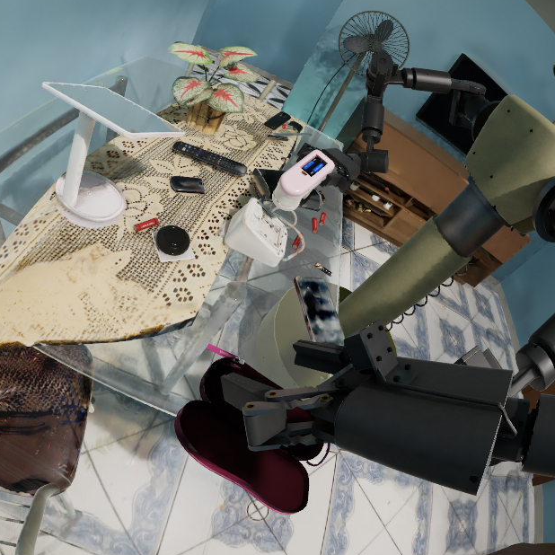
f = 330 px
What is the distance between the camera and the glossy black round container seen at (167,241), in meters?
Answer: 0.553 metres.
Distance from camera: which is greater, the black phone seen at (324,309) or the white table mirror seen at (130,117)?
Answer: The black phone.
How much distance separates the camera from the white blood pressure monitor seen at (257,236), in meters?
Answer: 0.614 metres.
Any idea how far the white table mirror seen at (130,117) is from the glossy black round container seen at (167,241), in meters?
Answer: 0.222 metres.
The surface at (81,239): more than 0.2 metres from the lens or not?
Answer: Yes.
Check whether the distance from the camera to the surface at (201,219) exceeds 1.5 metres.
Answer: No.
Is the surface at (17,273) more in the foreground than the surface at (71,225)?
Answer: Yes.
